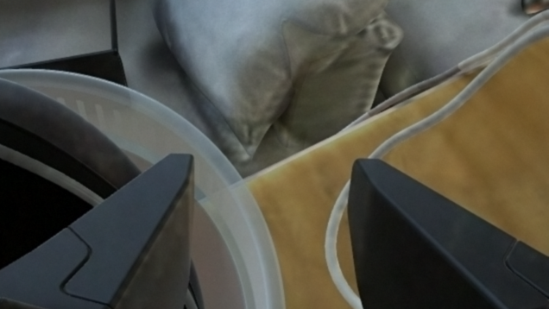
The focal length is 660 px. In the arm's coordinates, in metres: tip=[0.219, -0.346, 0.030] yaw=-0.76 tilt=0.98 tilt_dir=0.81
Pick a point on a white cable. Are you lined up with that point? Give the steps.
White cable: pixel (491, 70)
Spot straight below the gripper: (259, 246)
Error right in the picture ≈ 0.084 m
Error up in the picture ≈ 0.093 m
Picture right, in the arm's axes = (cos(yaw), sin(yaw)) = (cos(-0.76), sin(-0.76)) = (0.725, -0.689)
Picture up, in the arm's axes = (-sin(yaw), cos(yaw)) = (0.689, 0.725)
Move = error right × picture right + error up × picture up = 0.084 × (0.725, -0.689) + 0.093 × (0.689, 0.725) = (0.125, 0.010) m
New position = tip + move = (0.219, -0.346) + (0.125, 0.010) = (0.344, -0.336) m
Distance to move = √(0.125² + 0.010²) = 0.125 m
Lined up (within 0.02 m)? 0.125 ≥ 0.02, so no
